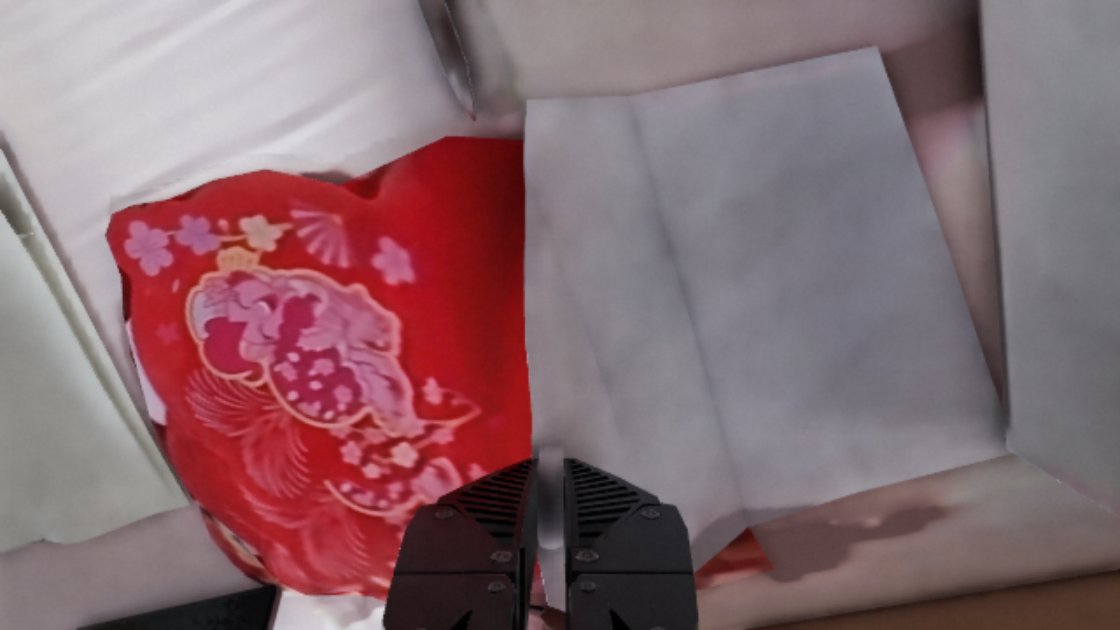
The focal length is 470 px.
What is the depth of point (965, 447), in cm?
21.9
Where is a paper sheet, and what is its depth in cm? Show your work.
Position in the image: (667, 251)
Endpoints: (657, 91), (778, 517)
Span in the image = √((778 - 657)² + (517 - 91)²) = 443 px
Physical span ≈ 20.7 cm
Depth = focal length × physical span / span in the image = 470 × 20.7 / 443 = 22.0 cm
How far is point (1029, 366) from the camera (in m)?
0.188
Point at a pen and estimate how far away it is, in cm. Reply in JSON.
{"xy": [448, 48], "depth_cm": 19.5}
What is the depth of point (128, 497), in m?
0.269
